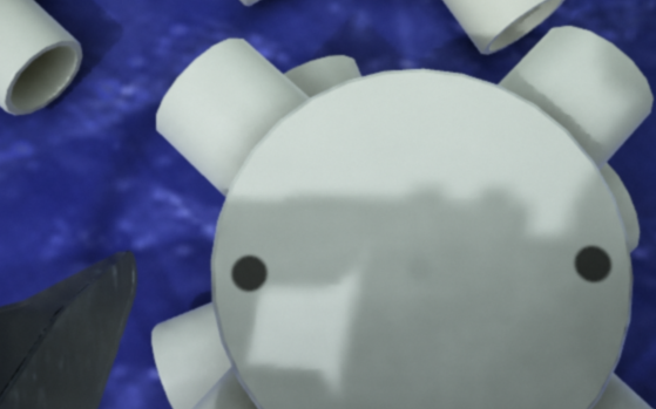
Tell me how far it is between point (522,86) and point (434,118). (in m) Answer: 0.024
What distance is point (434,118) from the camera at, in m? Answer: 0.125
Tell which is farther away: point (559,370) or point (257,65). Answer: point (257,65)
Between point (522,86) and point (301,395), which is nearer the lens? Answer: point (301,395)
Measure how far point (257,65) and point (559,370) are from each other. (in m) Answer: 0.074
